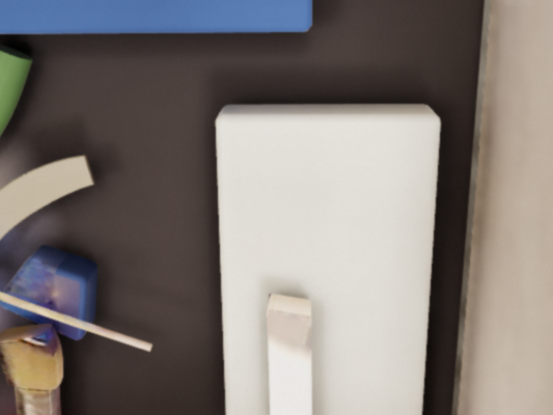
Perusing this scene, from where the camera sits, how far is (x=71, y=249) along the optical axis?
0.845ft

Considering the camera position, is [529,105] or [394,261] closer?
[529,105]

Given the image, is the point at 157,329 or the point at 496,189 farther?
the point at 157,329

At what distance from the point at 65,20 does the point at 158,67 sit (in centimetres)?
4.0

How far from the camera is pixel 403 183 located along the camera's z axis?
0.223 m

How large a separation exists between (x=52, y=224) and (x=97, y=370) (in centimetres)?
6.1

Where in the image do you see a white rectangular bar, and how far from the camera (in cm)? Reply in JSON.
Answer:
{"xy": [293, 371], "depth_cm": 23.1}

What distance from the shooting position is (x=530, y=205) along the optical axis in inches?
7.78

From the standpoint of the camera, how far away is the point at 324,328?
0.787ft

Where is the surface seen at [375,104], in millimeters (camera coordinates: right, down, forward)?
(33, -34, 235)

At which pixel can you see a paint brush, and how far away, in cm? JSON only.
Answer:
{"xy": [38, 380], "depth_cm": 25.0}

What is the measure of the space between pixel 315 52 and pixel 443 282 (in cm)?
9.4

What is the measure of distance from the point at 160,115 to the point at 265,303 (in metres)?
0.073

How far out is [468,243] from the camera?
0.864ft

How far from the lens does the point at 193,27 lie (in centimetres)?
20.3

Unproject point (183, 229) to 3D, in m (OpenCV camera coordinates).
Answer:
(-0.033, 0.008, 0.254)

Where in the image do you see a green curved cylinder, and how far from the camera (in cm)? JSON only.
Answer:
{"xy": [2, 90], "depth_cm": 22.6}

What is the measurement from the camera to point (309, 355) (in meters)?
0.229

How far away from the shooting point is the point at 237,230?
23.0 centimetres

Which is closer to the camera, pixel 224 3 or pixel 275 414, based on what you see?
pixel 224 3
